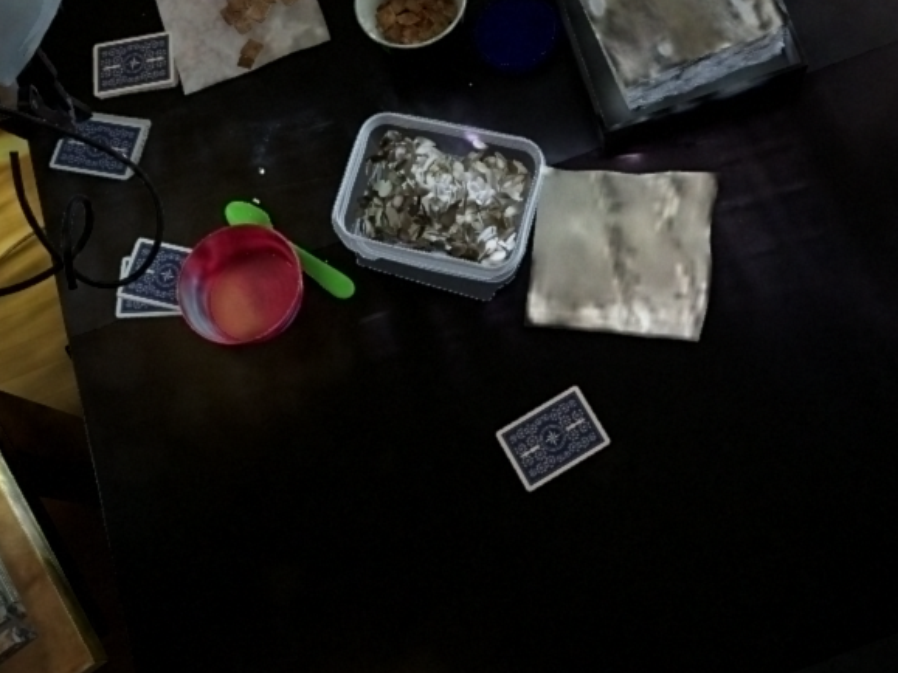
From this photo, how wide is the single playing card at (560, 436) in centimeters? Return JSON.

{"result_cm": 6.1}

What's the minimum gripper opening that fits around the napkin at (627, 276) in centimeters? Return JSON.

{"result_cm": 17.3}

The single playing card at (560, 436), length end to end in centimeters? Return JSON.

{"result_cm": 8.8}

I want to know how far the dark blue round lid at (511, 20) is from the napkin at (627, 276). Answer in centimeters. Return JSON.

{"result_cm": 30.7}

